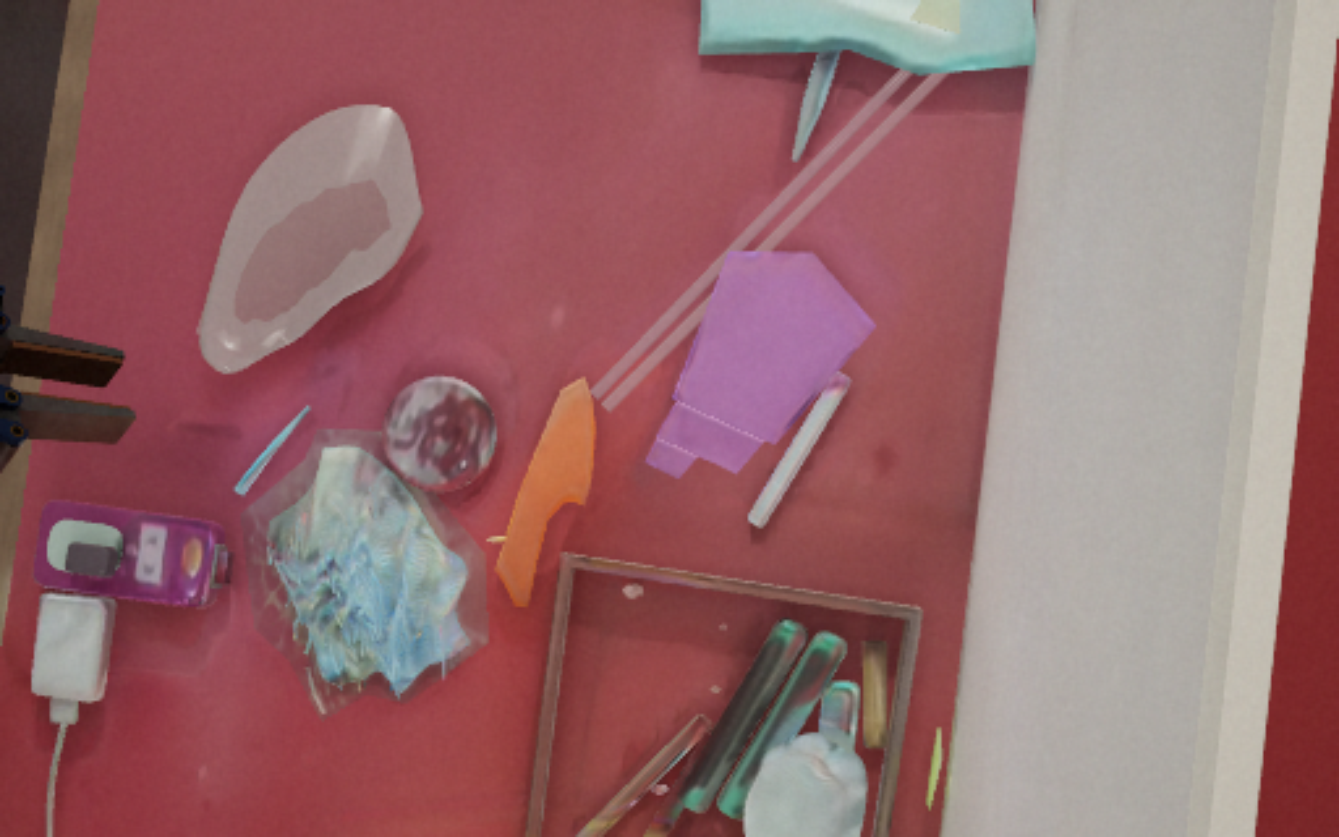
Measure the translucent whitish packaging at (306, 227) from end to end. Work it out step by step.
True size ≈ 15.2 cm
Opposite edges: (206, 300), (410, 152)
Apparent size = √((410 − 206)² + (300 − 152)²) = 252 px
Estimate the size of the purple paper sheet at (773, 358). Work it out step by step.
True size ≈ 14.1 cm
Opposite edges: (730, 470), (815, 254)
Apparent size = √((815 − 730)² + (470 − 254)²) = 232 px
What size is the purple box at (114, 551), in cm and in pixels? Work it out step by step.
True size ≈ 11.5 cm
Opposite edges: (36, 540), (232, 568)
Apparent size = √((232 − 36)² + (568 − 540)²) = 198 px
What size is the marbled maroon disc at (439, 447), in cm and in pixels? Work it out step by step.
True size ≈ 6.9 cm
Opposite edges: (439, 376), (439, 491)
Apparent size = 491 − 376 = 115 px
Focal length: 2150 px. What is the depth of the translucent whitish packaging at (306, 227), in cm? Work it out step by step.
Distance = focal length × true size / apparent size = 2150 × 15.2 / 252 = 129.7 cm
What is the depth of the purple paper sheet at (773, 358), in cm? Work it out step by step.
Distance = focal length × true size / apparent size = 2150 × 14.1 / 232 = 130.7 cm
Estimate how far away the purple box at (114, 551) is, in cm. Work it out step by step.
Distance = focal length × true size / apparent size = 2150 × 11.5 / 198 = 124.9 cm
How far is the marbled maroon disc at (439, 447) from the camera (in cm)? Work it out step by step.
Distance = focal length × true size / apparent size = 2150 × 6.9 / 115 = 129.0 cm
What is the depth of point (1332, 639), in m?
1.290
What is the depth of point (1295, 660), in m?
1.289
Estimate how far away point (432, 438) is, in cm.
129.2
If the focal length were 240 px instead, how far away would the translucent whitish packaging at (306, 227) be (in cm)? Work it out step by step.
Distance = focal length × true size / apparent size = 240 × 15.2 / 252 = 14.5 cm
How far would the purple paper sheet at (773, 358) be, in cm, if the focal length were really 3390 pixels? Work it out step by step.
Distance = focal length × true size / apparent size = 3390 × 14.1 / 232 = 206.0 cm
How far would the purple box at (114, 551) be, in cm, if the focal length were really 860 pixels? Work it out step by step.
Distance = focal length × true size / apparent size = 860 × 11.5 / 198 = 49.9 cm
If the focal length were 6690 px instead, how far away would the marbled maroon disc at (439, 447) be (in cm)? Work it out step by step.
Distance = focal length × true size / apparent size = 6690 × 6.9 / 115 = 401.4 cm
